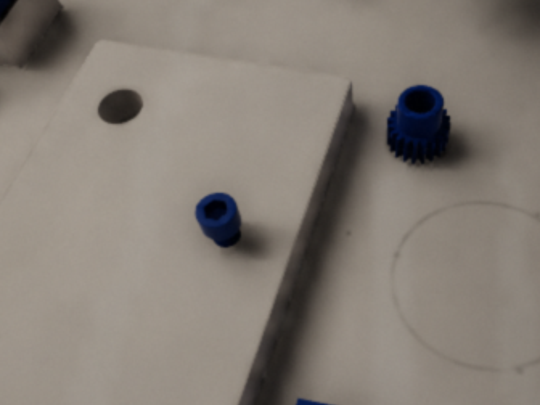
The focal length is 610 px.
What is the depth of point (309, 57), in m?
0.250
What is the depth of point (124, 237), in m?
0.200
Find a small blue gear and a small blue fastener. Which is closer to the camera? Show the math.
Small blue gear: pixel (407, 132), depth ≈ 21.3 cm
Small blue fastener: pixel (214, 225), depth ≈ 18.1 cm
Comparison: 18.1 < 21.3
Answer: small blue fastener
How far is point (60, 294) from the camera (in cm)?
19.2
